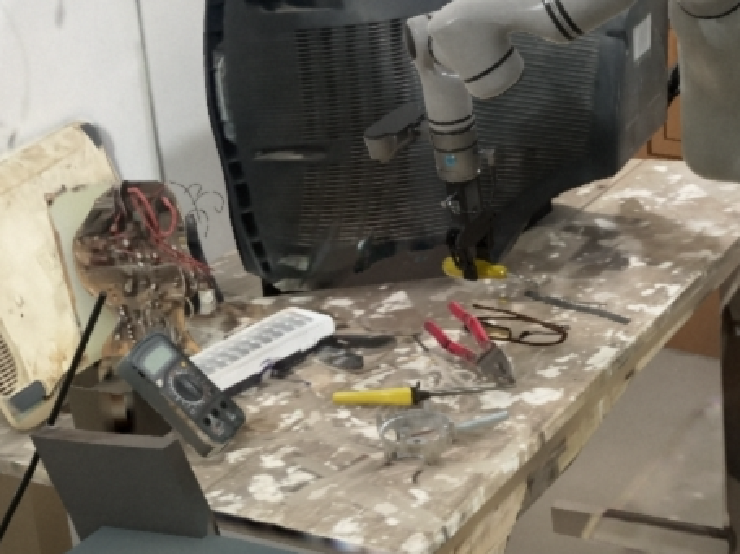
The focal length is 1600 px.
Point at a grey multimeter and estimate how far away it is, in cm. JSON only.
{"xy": [165, 385], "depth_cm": 178.6}
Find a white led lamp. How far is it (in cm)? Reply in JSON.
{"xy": [282, 338], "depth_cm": 200.2}
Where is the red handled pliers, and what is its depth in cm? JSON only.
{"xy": [501, 367], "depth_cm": 189.8}
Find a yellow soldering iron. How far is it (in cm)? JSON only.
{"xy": [397, 397], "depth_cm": 186.2}
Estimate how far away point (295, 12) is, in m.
2.09
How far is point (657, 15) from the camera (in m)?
2.24
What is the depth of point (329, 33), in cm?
209.8
